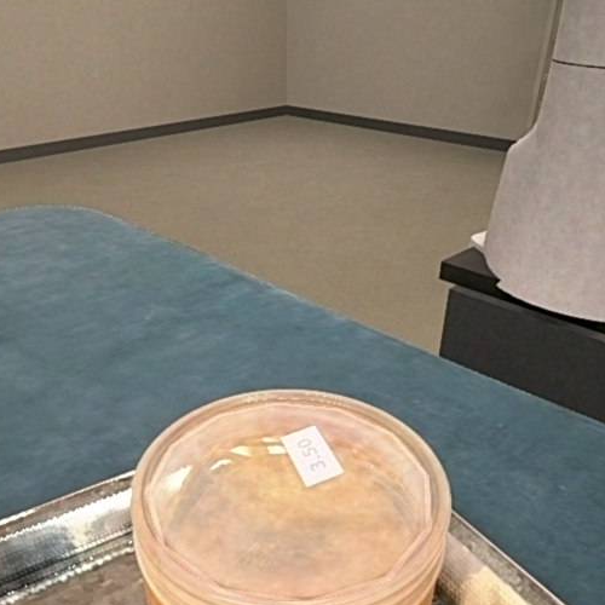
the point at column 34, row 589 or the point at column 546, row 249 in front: The point at column 34, row 589
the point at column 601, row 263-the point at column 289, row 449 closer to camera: The point at column 289, row 449
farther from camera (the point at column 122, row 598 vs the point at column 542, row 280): The point at column 542, row 280
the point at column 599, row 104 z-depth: 36.2 cm
